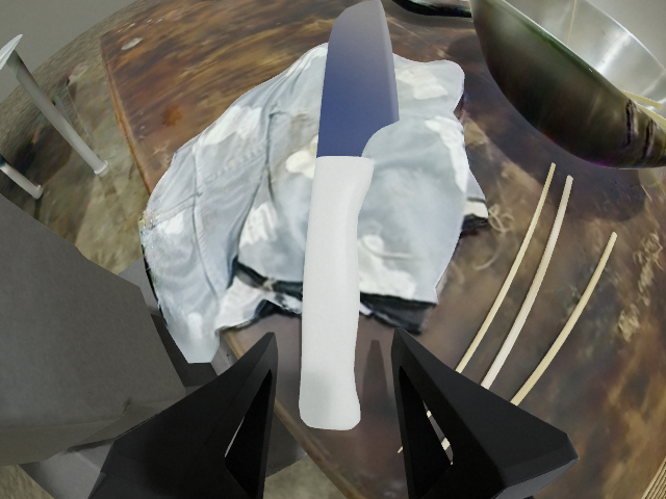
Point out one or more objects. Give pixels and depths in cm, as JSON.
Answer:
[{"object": "kitchen knife", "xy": [355, 67], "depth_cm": 14.3}, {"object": "thin wooden skewer", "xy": [504, 355], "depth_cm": 12.4}]

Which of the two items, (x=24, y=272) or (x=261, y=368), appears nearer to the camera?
(x=261, y=368)

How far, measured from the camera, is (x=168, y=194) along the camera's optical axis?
161 mm

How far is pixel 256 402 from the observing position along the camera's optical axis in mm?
92

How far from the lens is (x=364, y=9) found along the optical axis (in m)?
0.154

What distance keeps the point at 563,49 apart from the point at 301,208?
0.161 meters

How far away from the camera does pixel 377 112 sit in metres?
0.137

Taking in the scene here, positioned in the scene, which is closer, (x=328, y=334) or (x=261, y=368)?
(x=261, y=368)

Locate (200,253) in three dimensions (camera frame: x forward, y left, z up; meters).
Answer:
(0.141, 0.068, -0.002)

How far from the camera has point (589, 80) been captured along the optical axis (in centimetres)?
9.2

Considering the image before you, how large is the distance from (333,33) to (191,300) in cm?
17.6

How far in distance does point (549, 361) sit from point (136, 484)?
177 millimetres

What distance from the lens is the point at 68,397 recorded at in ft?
0.390

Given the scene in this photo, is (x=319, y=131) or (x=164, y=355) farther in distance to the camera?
(x=164, y=355)

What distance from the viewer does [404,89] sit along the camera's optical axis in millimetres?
150

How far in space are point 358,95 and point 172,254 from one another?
0.135 meters

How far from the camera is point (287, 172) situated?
0.136 meters

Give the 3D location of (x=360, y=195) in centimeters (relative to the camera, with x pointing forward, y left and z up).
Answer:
(12.5, -1.2, 2.3)
